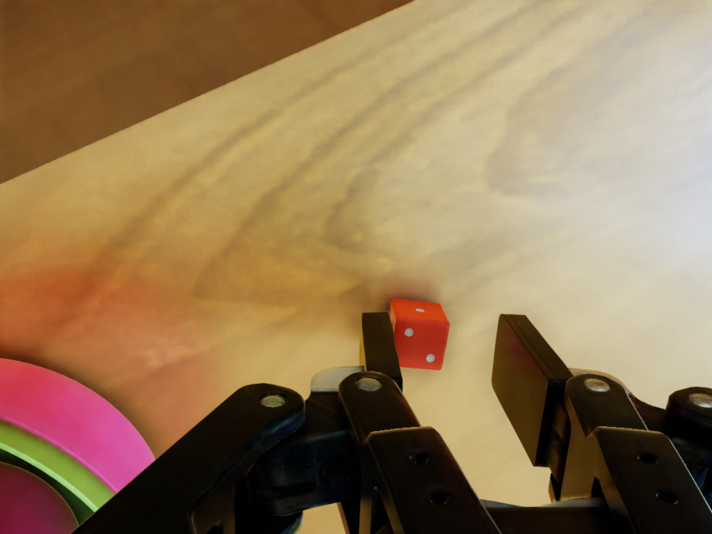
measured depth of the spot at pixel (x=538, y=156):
0.179 meters
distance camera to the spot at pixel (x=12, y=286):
0.183 meters
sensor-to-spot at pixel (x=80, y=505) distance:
0.190 meters
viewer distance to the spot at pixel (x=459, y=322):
0.194 meters
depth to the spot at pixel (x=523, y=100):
0.174 meters
